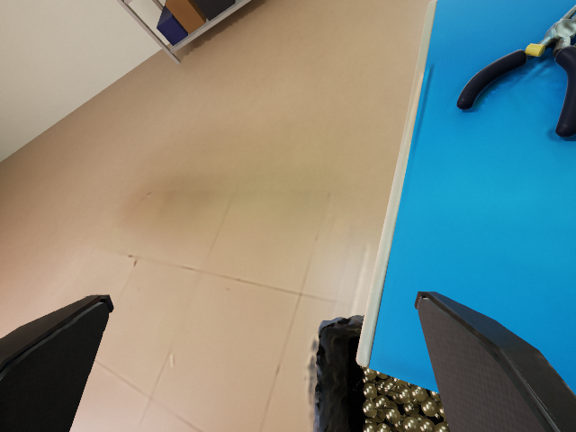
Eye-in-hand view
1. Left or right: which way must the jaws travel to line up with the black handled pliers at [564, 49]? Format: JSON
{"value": "right"}
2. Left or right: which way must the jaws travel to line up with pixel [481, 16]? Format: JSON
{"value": "right"}
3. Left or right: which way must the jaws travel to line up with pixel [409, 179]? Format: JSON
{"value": "right"}
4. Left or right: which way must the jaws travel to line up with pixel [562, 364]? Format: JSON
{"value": "right"}
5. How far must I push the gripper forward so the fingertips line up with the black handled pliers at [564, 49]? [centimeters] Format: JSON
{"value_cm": 20.2}
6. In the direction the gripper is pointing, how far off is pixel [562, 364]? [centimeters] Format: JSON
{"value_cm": 4.7}
